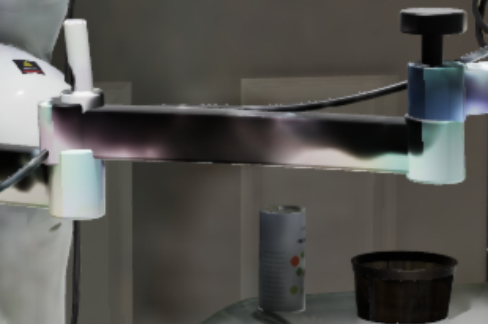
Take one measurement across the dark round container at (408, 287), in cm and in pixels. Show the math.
Real size ≈ 8.3 cm
Edges: (354, 287), (451, 287)
Size in pixels = 451 − 354 = 97 px
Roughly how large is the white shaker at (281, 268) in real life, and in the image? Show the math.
Real size ≈ 9.3 cm
Edges: (281, 311), (283, 204)
Size in pixels = √((283 − 281)² + (311 − 204)²) = 107 px
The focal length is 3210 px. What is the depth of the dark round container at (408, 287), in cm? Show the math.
Depth = focal length × real size ÷ size in pixels = 3210 × 8.3 ÷ 97 = 274.7 cm
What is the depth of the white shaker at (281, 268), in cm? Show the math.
Depth = focal length × real size ÷ size in pixels = 3210 × 9.3 ÷ 107 = 279.0 cm
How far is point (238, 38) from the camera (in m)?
3.970
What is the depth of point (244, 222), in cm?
402.9
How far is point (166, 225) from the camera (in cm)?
400.2
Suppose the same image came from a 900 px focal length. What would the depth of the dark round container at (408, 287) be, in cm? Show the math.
Depth = focal length × real size ÷ size in pixels = 900 × 8.3 ÷ 97 = 77.0 cm
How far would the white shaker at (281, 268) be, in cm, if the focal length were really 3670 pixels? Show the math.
Depth = focal length × real size ÷ size in pixels = 3670 × 9.3 ÷ 107 = 319.0 cm
